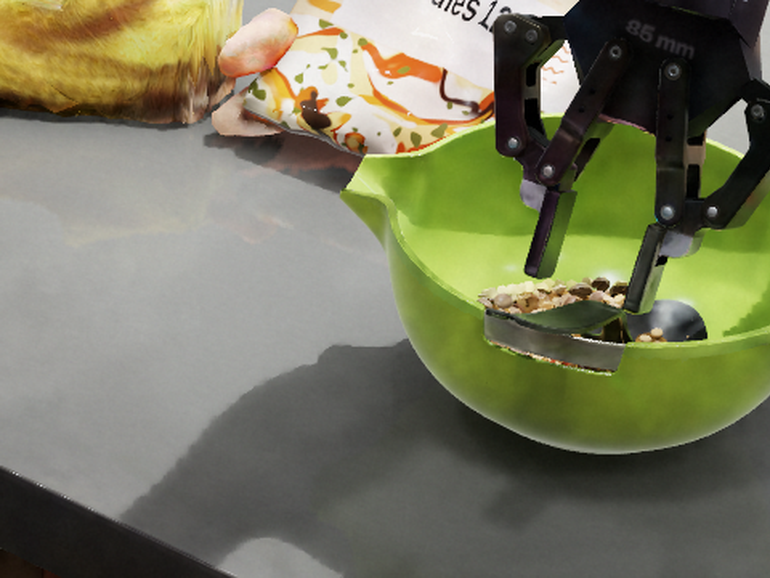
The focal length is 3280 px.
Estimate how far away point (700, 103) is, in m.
1.323
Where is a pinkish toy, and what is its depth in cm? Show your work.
Pixel: (257, 37)
Edge pixels: (225, 75), (291, 17)
Span in the image = sqrt((291 - 225)^2 + (75 - 17)^2) = 88 px
Physical span: about 4.2 cm
Depth = focal length * physical span / span in the image = 3280 * 4.2 / 88 = 156.5 cm
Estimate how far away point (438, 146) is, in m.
1.429
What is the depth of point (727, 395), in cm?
134.5
